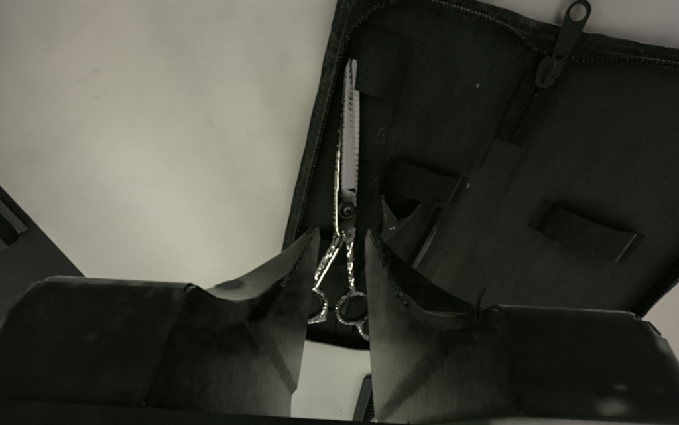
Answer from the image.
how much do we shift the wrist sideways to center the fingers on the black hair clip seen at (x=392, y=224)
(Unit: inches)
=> Right 1.1in.
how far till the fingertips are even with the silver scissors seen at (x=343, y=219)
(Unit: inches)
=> Around 0.6in.
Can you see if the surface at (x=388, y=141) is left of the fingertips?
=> No.
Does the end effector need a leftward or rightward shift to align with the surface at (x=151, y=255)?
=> Left.
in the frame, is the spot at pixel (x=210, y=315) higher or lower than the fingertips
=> Lower.
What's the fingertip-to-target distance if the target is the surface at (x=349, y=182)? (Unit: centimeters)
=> Around 2.8cm.
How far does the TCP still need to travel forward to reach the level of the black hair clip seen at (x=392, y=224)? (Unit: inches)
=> Around 0.7in.
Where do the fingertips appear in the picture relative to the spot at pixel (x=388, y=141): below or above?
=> Below.
